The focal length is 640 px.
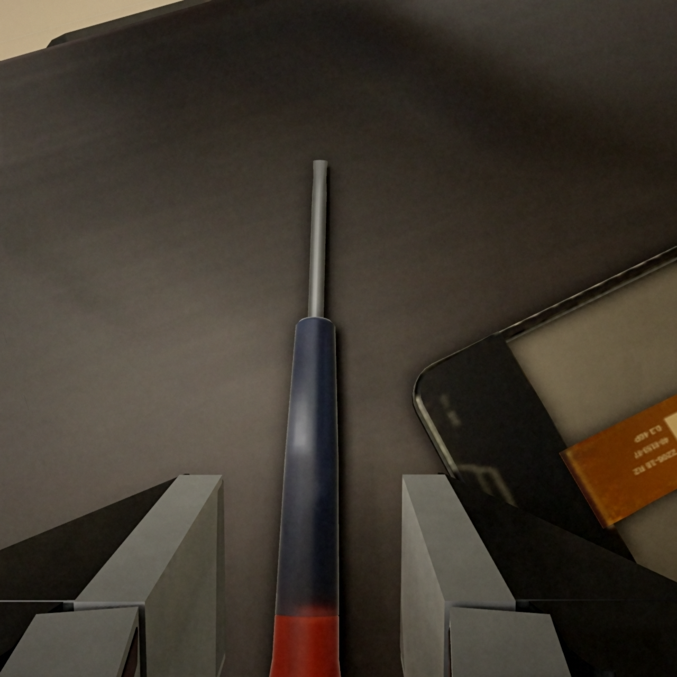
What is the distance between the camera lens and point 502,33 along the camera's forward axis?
17.5 centimetres

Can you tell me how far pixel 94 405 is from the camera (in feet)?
0.471

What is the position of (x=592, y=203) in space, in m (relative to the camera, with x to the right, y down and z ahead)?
(0.063, -0.034, 0.160)

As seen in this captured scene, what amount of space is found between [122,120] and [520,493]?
13.3cm

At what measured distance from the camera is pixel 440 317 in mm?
151

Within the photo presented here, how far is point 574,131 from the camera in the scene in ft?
0.544

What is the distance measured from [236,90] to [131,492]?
0.104 metres

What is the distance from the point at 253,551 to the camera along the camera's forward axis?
0.135 m

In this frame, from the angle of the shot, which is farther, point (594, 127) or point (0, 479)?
point (594, 127)

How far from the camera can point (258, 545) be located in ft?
0.444

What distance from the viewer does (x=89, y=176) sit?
0.160 metres

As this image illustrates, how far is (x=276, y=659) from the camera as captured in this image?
11.8cm

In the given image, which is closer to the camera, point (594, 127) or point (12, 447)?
point (12, 447)

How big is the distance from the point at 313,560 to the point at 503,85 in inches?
5.08

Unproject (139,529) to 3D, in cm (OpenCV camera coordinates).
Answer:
(-2.2, 2.1, 7.0)

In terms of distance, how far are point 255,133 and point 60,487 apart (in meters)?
0.097

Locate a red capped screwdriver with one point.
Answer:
[309,474]
